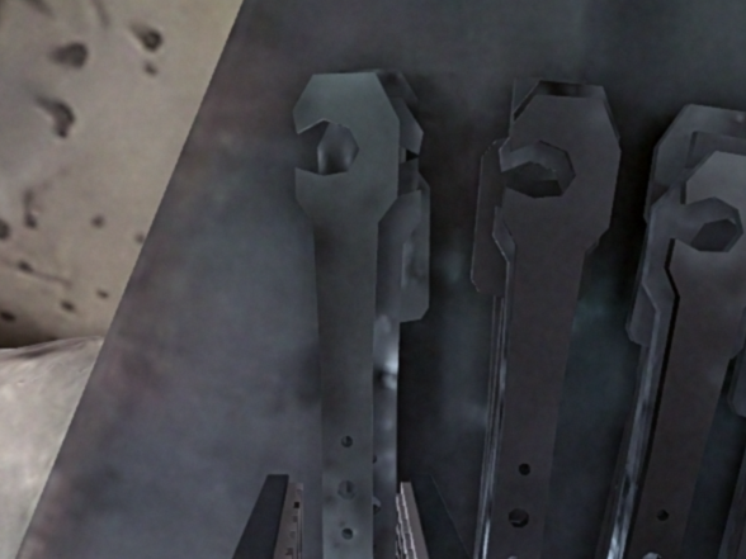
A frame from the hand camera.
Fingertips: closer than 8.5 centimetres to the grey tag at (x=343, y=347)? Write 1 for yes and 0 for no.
1
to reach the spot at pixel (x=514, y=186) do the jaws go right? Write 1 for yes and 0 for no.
1
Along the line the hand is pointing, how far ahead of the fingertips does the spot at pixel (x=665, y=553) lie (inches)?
0.5 inches
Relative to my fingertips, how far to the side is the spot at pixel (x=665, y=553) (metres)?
Right by 0.076 metres
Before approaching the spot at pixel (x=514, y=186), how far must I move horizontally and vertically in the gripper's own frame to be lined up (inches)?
Right by 1.5 inches; up by 2.9 inches
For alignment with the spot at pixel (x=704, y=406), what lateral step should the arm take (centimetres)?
Right by 8.3 centimetres
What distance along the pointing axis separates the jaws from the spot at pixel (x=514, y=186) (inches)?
0.7 inches
